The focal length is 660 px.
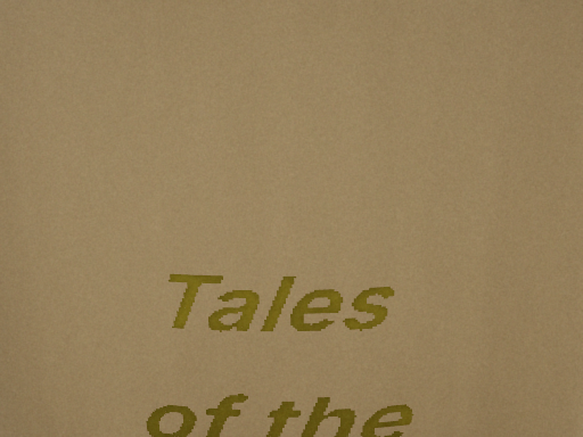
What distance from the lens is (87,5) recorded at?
0.115 feet

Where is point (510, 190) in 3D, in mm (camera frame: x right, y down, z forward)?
(13, -2, 39)

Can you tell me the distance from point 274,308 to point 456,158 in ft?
0.044

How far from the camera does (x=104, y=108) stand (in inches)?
1.44

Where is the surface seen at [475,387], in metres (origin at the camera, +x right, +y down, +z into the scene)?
(0.012, 0.011, 0.042)

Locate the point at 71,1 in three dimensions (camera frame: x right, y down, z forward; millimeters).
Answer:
(-12, -12, 35)

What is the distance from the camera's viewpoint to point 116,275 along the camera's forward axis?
0.130ft

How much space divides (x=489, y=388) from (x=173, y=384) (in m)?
0.020

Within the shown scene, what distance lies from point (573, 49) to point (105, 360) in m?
0.034

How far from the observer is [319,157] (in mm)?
36

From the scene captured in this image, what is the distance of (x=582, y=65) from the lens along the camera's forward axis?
0.038 metres

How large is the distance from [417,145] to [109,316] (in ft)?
0.070

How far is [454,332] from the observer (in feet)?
0.132

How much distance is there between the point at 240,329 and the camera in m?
0.039

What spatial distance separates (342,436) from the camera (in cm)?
4.1

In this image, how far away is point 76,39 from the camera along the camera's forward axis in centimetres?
3.6
